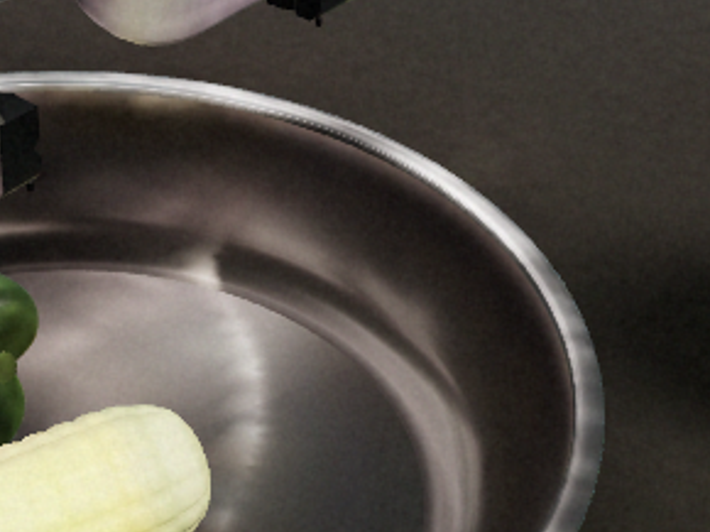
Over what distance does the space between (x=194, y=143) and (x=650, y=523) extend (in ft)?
0.51

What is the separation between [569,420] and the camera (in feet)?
1.30

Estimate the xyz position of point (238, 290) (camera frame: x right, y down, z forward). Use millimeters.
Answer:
(-30, 6, 482)

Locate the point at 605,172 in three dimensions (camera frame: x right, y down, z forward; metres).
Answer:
(0.073, -0.027, 0.541)

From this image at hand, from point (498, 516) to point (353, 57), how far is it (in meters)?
0.22

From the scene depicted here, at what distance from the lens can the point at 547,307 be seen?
16.62 inches

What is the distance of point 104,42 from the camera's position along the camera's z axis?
1.924ft

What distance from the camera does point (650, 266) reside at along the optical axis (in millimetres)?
505

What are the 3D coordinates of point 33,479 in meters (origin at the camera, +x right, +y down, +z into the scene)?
(-0.063, 0.042, 0.377)

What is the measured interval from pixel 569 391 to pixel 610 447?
47mm

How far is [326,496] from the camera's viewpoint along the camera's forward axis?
0.42 metres

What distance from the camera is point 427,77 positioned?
22.84 inches

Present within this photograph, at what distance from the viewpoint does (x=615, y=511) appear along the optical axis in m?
0.43

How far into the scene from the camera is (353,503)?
0.42 metres

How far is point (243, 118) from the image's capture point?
1.595ft
